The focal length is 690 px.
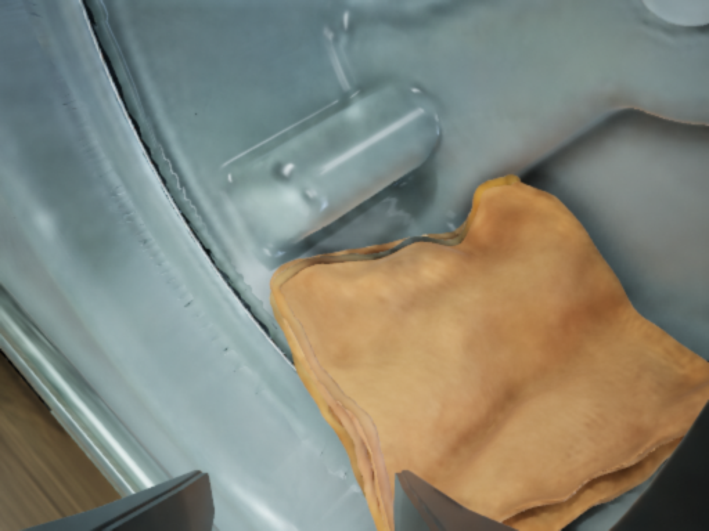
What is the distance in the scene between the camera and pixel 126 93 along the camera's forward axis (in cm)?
18.2

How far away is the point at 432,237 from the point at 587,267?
49 millimetres

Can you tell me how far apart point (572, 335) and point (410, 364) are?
0.050m

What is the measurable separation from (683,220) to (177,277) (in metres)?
0.144

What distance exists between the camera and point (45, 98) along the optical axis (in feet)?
0.604

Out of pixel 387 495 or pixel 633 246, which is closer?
pixel 387 495

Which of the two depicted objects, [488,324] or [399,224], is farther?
[399,224]

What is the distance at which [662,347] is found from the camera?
0.611 ft

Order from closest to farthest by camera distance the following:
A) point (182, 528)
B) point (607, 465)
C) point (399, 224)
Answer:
point (182, 528) < point (607, 465) < point (399, 224)

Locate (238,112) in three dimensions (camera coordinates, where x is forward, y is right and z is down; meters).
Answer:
(0.201, -0.034, -0.045)

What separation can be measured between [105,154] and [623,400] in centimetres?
15.5

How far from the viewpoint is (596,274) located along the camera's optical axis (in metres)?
0.199

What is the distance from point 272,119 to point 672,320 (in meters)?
0.133

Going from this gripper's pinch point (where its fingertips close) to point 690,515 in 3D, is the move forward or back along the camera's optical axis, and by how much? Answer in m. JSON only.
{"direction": "back", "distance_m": 0.103}

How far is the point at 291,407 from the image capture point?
200mm

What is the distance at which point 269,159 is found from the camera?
19.2 cm

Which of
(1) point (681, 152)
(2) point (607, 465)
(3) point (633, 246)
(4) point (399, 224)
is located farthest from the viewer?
(4) point (399, 224)

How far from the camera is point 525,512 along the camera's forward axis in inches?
6.28

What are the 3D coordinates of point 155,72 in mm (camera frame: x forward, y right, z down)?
(184, -53, -52)

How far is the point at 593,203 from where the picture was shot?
20.4 cm

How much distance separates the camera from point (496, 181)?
0.207 m

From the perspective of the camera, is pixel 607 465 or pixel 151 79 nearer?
pixel 607 465

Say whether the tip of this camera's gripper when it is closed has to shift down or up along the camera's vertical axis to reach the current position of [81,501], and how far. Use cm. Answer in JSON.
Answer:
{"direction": "down", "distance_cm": 4.7}

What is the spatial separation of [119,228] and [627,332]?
148 mm

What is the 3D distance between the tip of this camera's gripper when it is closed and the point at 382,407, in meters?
0.047

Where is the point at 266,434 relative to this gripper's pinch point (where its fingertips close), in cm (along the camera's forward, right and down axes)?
(7.3, -1.6, 0.8)

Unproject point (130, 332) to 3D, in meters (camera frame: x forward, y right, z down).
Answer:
(0.198, -0.065, 0.019)
